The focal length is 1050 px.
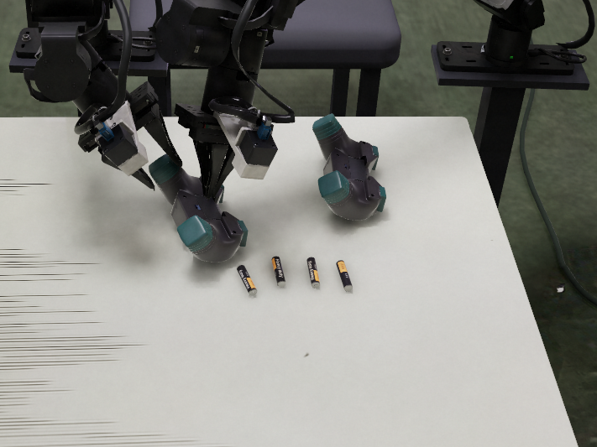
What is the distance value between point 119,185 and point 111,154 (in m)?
0.202

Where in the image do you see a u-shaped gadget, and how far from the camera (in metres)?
(213,236), 1.184 metres

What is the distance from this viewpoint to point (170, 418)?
104.9cm

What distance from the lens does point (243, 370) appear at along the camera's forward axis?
110.2 cm

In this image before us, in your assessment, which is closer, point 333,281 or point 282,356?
point 282,356

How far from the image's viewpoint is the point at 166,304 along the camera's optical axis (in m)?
1.169

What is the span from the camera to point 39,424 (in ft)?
3.393

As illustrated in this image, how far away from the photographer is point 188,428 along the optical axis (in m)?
1.041

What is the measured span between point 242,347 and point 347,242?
0.213 metres

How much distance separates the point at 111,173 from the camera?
4.407ft

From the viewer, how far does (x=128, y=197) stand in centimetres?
130.8

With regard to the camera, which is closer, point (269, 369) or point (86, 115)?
point (269, 369)

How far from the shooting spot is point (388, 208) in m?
1.319

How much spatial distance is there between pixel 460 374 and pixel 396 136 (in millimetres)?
430

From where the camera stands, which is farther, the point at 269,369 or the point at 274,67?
the point at 274,67

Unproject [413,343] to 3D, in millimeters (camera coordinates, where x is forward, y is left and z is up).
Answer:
(1144, -126, -131)

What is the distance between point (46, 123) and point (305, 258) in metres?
0.428

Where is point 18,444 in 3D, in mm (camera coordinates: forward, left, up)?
(1015, 271, -214)
